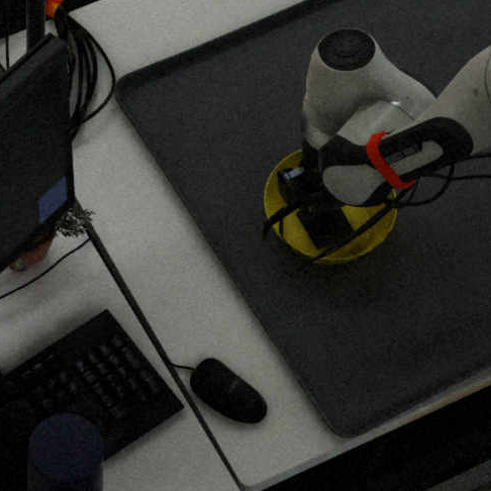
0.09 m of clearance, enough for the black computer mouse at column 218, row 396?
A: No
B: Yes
B
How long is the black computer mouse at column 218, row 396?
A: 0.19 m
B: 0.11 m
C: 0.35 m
B
